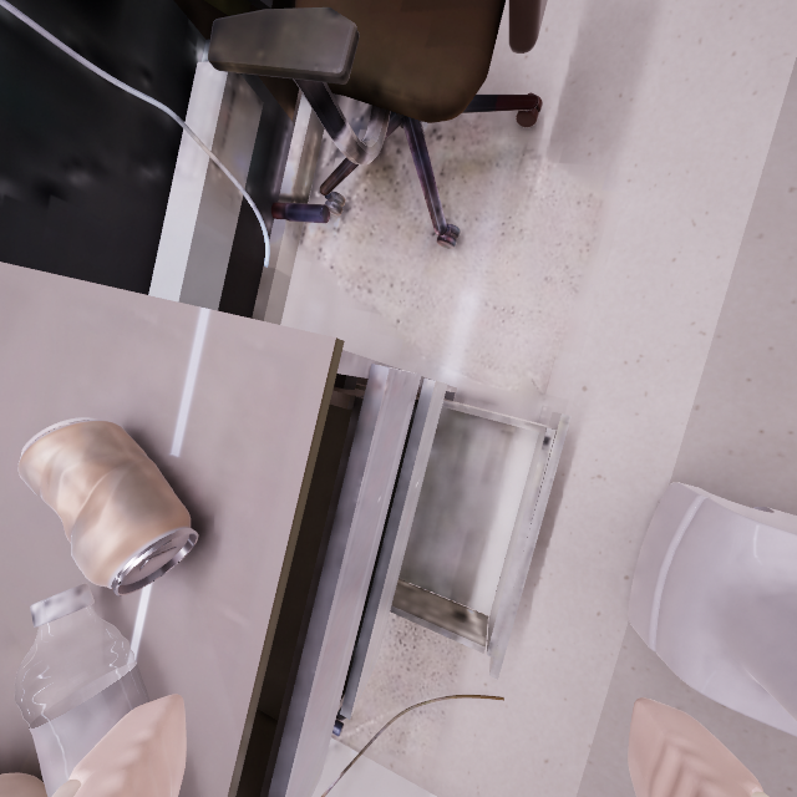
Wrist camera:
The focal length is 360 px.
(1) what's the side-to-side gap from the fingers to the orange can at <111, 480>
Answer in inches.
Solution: 7.5in to the left
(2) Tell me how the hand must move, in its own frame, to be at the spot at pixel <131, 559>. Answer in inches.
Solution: 6.6in to the left, then 1.1in down, then 4.8in forward
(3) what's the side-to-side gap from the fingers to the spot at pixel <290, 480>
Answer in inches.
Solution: 3.1in to the left
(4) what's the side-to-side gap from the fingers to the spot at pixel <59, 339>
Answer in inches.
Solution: 12.0in to the left
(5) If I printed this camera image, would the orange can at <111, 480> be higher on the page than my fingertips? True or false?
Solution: true
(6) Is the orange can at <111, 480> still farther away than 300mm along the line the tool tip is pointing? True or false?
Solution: false
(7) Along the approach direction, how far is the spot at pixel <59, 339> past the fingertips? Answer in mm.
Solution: 237mm
